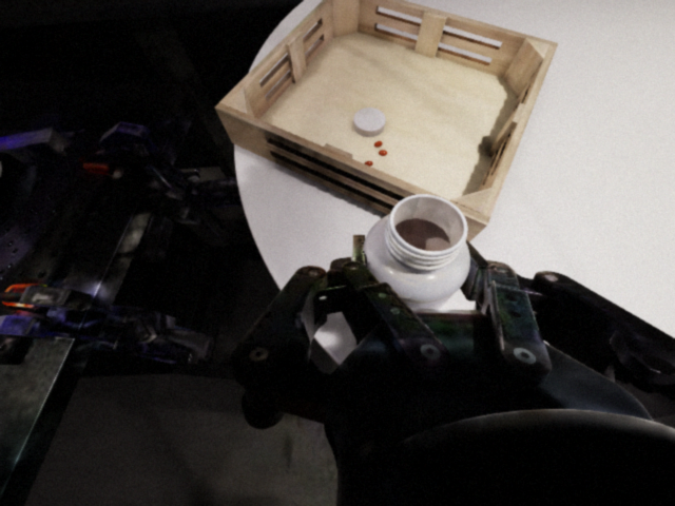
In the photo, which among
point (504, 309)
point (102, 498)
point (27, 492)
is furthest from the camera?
point (102, 498)

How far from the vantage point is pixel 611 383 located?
71mm

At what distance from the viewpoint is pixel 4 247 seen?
30.6 cm

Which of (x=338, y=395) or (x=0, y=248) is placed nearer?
(x=338, y=395)

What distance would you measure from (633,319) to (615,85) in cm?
46.0

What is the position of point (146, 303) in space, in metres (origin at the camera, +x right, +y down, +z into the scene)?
(-0.815, 0.213, 1.115)

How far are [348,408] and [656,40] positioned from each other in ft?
2.22

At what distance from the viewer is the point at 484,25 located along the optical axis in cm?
32.8

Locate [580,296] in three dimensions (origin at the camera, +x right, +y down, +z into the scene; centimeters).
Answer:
(9.4, 1.7, 10.1)

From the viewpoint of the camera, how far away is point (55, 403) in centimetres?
25.9

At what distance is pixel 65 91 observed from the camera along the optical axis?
0.44 metres

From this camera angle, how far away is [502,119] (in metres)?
0.33

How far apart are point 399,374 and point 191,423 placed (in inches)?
56.00

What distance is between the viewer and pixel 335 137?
327 mm

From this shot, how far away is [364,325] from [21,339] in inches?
14.63

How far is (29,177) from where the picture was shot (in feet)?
1.14

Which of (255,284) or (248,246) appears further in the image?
(248,246)
